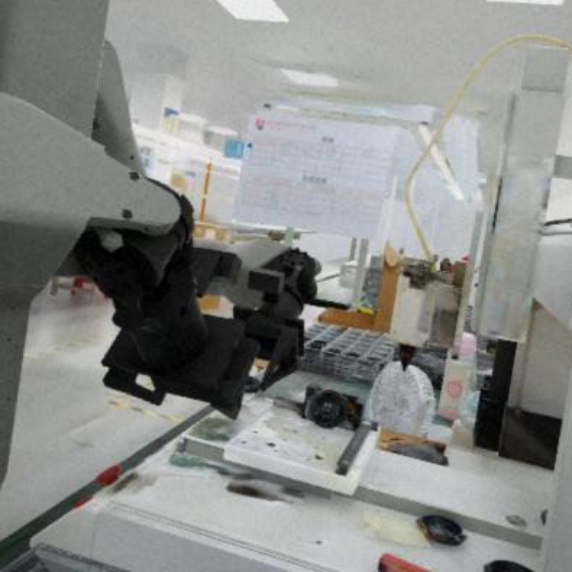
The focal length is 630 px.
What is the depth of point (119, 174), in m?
0.398
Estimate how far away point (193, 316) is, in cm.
48.0
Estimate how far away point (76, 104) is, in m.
0.849
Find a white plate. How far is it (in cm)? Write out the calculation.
Pixel: (277, 432)
Edges: (253, 421), (370, 456)
Apparent size = sqrt((370 - 253)**2 + (456 - 421)**2) = 122 px
Physical size ~ 15.5 cm
Distance = focal length * physical size / apparent size = 630 * 15.5 / 122 = 80.0 cm
